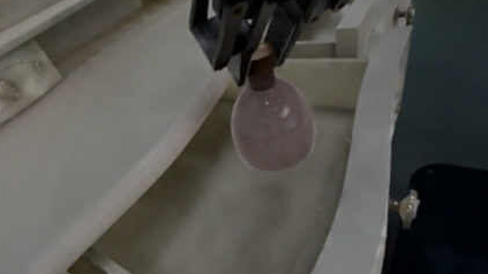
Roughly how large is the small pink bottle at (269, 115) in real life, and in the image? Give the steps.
True span ~ 8.6 cm
Opposite edges: (260, 76), (283, 170)
Span in pixels = sqrt((283 - 260)**2 + (170 - 76)**2) = 97 px
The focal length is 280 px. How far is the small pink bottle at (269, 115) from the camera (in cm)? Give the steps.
Depth = focal length * true span / span in pixels = 280 * 8.6 / 97 = 24.8 cm
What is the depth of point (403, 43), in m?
0.31
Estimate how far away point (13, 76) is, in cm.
41.4
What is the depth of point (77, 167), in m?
0.27
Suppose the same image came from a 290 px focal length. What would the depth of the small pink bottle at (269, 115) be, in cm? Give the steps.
Depth = focal length * true span / span in pixels = 290 * 8.6 / 97 = 25.7 cm
